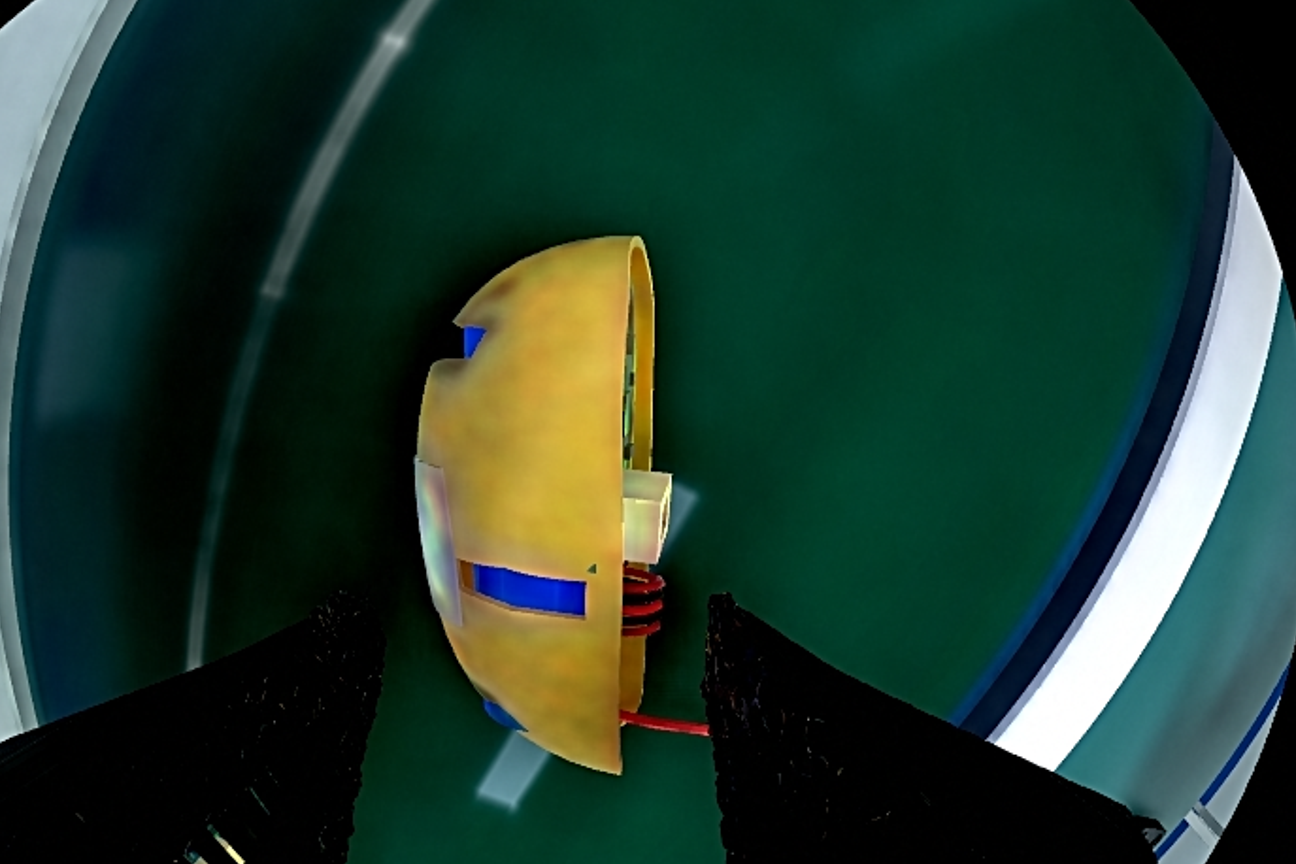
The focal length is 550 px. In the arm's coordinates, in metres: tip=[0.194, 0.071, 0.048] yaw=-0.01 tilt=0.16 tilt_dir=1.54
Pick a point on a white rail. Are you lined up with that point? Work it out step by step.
White rail: at (1172, 463)
Where the gripper would land: (540, 609)
Error right in the image: about 0.162 m
Error up in the image: about 0.037 m
Image right, in the arm's axes = (cos(yaw), sin(yaw)) = (cos(-0.01), sin(-0.01)) = (1.000, -0.010)
Image up, in the arm's axes = (-sin(yaw), cos(yaw)) = (0.010, 1.000)
Move = error right * image right + error up * image up = 0.162 * (1.000, -0.010) + 0.037 * (0.010, 1.000) = (0.162, 0.035) m
Target = tip + move = (0.194, 0.071) + (0.162, 0.035) = (0.356, 0.106) m
Length of the move = sqrt(0.162^2 + 0.035^2) = 0.166 m
Lined up (within 0.02 m)? 0.166 >= 0.02, so no
